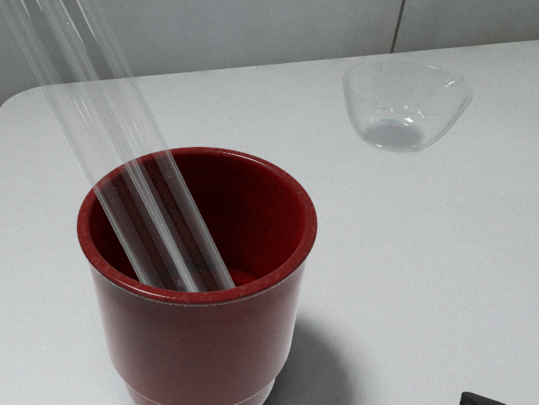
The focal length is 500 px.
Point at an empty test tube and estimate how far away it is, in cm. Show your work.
Location: (44, 37)
Edges: (68, 139), (115, 117)
Span in pixels = √((115 - 68)² + (139 - 117)²) = 52 px
True span ≈ 1.7 cm
Distance from the camera = focal length × true span / span in pixels = 500 × 1.7 / 52 = 16.3 cm
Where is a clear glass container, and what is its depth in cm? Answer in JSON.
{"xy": [419, 107], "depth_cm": 38.9}
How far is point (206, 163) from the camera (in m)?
0.204
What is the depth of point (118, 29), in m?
0.440
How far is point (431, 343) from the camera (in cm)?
23.4
